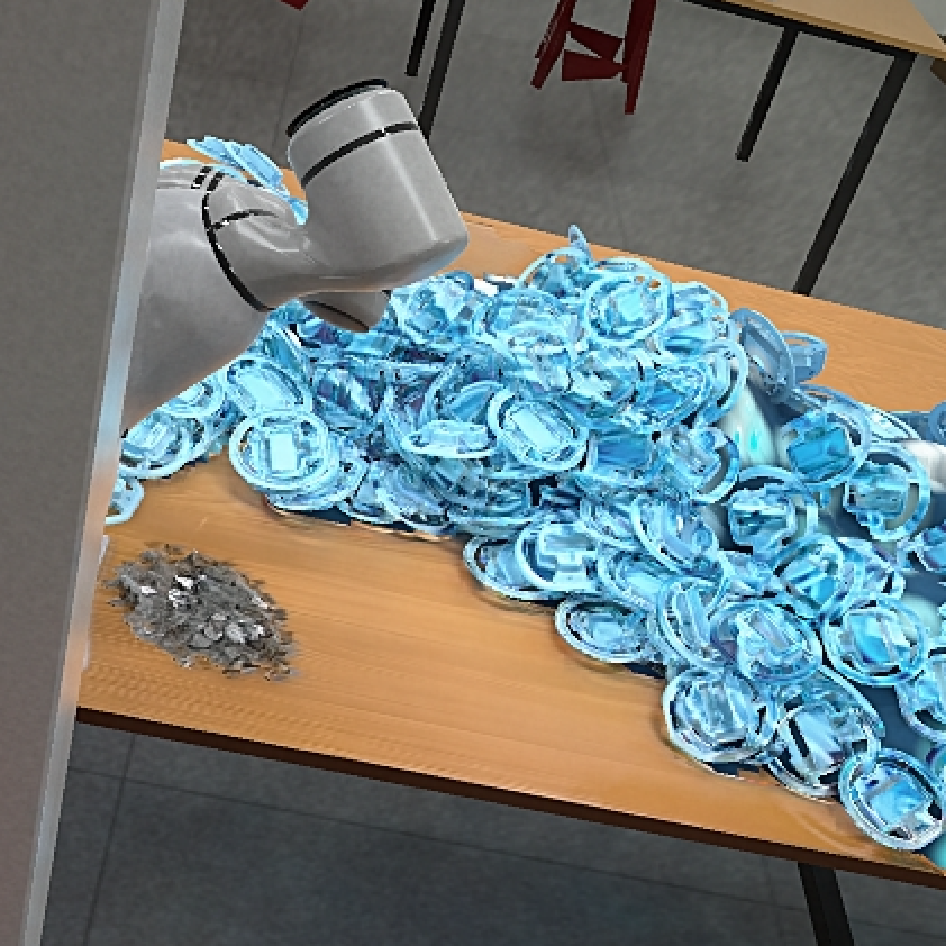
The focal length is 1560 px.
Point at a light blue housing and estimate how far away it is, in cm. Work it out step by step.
Position in the image: (598, 380)
Edges: (571, 370), (648, 399)
Apparent span = sqrt((648 - 571)^2 + (399 - 370)^2) = 82 px
Real span ≈ 8.4 cm
Distance = focal length * real span / apparent span = 1560 * 8.4 / 82 = 159.8 cm
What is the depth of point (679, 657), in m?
1.457
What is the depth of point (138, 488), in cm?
153.1
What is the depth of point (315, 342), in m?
1.712
